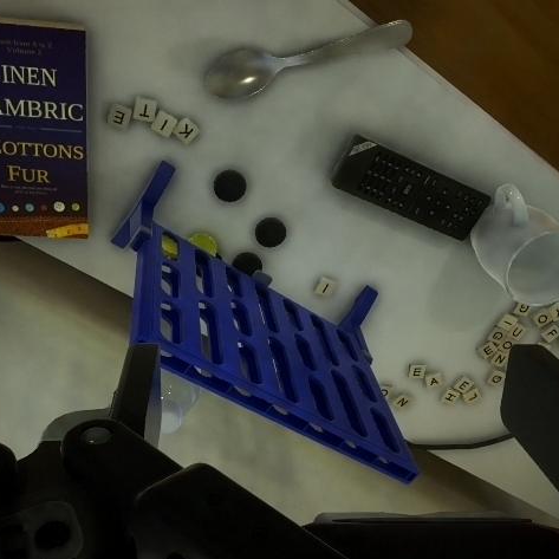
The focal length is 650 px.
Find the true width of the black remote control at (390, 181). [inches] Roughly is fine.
2
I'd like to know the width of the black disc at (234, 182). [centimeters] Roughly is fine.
3
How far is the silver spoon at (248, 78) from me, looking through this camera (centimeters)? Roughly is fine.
60
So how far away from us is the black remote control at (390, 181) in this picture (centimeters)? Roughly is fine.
64
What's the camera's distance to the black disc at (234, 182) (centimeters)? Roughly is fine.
64
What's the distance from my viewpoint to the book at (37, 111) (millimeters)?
565
